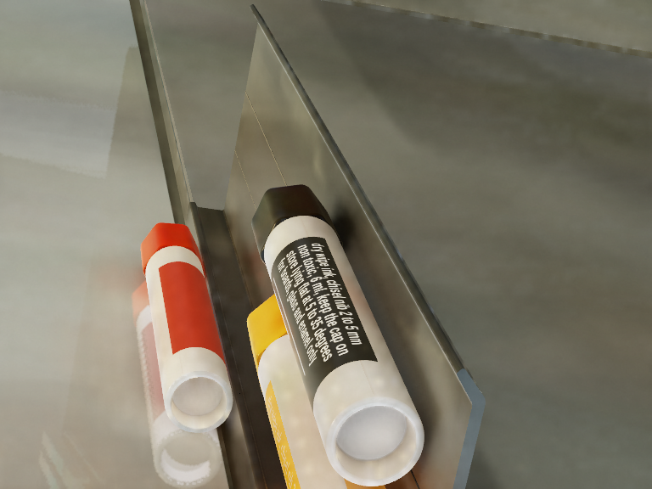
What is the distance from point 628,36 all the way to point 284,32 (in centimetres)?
35.4

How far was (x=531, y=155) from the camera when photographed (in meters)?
0.770

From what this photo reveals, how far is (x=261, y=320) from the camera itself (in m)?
0.357

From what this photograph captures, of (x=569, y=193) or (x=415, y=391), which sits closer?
(x=415, y=391)

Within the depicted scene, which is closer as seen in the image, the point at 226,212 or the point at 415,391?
the point at 415,391

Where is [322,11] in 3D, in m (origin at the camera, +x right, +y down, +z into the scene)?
(-0.002, -0.149, 1.055)

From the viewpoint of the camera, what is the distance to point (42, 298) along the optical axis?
0.471m

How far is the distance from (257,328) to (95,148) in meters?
0.292

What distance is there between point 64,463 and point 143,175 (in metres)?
0.248

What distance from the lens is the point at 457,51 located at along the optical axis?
3.319ft

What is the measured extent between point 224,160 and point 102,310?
0.188 m

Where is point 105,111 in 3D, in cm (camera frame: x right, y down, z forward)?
(-9.3, -5.6, 69.1)

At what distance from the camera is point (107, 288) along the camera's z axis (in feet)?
1.604

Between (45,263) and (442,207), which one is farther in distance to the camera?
(442,207)

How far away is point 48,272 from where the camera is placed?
49.2cm

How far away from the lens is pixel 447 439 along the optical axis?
265 mm

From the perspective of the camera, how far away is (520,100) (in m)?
0.898
